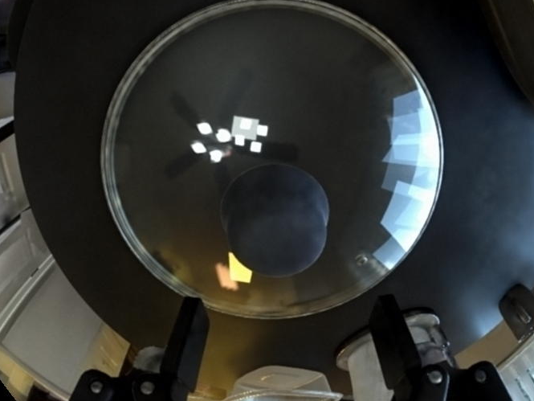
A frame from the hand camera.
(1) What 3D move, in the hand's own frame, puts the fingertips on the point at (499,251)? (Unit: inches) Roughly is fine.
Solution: 12 inches to the right, 4 inches down and 4 inches forward
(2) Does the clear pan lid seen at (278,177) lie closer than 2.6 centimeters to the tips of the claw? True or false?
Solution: false
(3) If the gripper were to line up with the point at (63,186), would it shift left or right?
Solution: left
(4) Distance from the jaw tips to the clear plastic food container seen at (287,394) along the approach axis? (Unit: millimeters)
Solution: 31 millimeters
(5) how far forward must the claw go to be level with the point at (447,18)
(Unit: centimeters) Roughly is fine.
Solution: 9 centimeters
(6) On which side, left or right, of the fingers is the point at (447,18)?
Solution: right
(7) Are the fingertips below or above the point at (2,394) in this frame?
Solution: above
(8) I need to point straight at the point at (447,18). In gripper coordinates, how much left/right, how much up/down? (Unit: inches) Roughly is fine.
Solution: 5 inches to the right and 6 inches up
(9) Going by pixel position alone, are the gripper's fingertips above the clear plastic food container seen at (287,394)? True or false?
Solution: true
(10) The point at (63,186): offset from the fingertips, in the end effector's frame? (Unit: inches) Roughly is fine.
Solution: 8 inches to the left, 1 inch up and 3 inches forward
